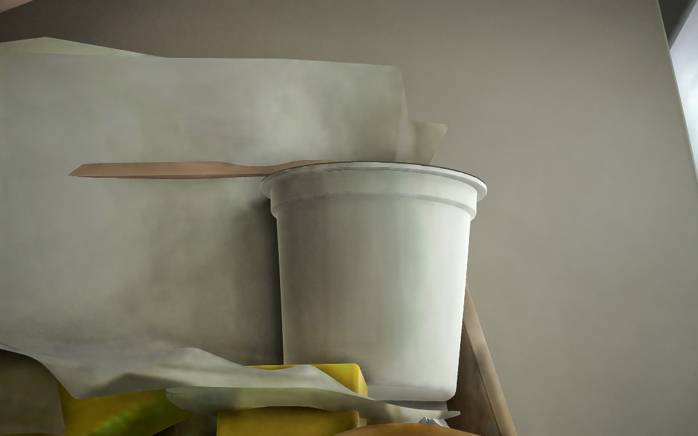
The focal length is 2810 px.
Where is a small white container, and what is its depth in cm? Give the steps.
Pixel: (411, 232)
Edge pixels: (279, 263), (464, 292)
Size in pixels = √((464 - 279)² + (292 - 263)²) = 187 px
Real size ≈ 4.0 cm
Depth = focal length × real size / size in pixels = 2810 × 4.0 / 187 = 60.1 cm
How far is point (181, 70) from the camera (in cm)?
63.8
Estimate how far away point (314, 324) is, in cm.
59.7
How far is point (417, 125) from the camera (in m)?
0.640
